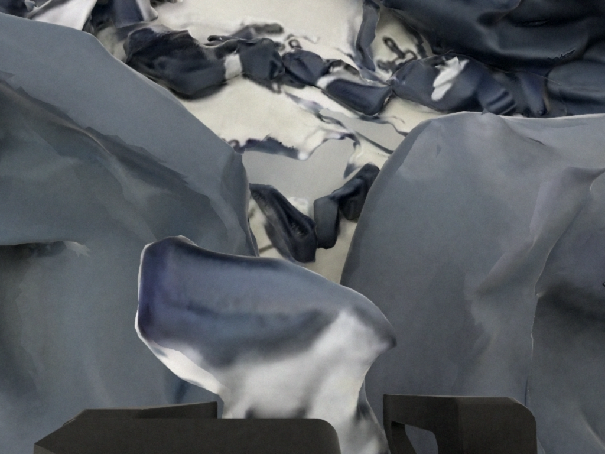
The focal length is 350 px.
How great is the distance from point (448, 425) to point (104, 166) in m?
0.24

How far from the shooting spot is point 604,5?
53.6 cm

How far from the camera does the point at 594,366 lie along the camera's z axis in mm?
318

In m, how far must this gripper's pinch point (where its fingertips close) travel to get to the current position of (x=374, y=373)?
0.17

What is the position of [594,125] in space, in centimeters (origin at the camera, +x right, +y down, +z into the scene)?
(22.7, -7.9, 27.2)

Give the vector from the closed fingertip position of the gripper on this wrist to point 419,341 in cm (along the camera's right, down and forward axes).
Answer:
(9.6, 0.8, 12.4)

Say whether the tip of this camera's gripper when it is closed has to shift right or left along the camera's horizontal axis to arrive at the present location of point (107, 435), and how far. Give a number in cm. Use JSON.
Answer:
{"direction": "left", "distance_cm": 4.6}

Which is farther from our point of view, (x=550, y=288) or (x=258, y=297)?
(x=550, y=288)

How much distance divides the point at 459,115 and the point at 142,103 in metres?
0.25

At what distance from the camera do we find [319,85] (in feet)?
1.95

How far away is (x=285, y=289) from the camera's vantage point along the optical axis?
146 millimetres

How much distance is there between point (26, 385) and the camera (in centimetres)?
29.0

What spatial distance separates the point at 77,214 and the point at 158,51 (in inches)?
15.67

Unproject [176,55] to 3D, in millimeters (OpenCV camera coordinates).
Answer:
(-203, -276, 560)

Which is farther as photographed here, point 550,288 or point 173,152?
point 550,288

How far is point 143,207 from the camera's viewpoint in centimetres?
24.4

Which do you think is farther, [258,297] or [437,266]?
[437,266]

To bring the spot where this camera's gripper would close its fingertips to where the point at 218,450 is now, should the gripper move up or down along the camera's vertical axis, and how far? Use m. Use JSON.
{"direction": "up", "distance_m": 0.035}

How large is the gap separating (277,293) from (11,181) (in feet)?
0.71

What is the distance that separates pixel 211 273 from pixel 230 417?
0.06 m

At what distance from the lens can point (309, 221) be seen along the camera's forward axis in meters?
0.50

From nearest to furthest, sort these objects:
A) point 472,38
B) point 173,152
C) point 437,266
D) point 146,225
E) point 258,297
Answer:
point 258,297, point 173,152, point 146,225, point 437,266, point 472,38

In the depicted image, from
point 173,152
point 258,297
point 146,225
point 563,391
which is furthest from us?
point 563,391

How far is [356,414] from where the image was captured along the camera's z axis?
14.9 cm

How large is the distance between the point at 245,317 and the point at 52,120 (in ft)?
0.58

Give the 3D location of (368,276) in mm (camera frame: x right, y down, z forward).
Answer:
(62, 46, 325)

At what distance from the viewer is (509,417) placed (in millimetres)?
91
